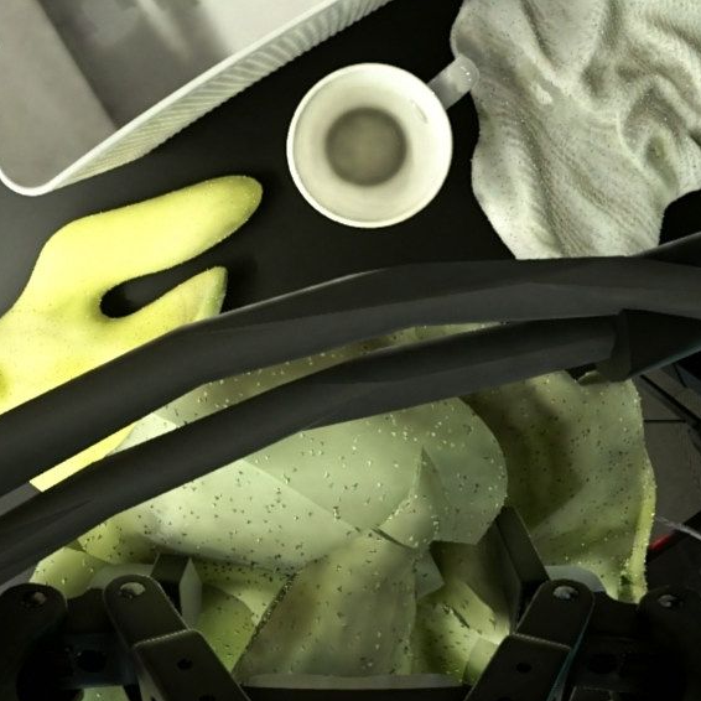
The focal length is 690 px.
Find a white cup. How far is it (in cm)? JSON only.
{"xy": [382, 139], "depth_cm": 43.7}
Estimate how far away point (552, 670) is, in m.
0.091
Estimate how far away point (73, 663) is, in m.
0.113
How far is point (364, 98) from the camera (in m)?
0.402
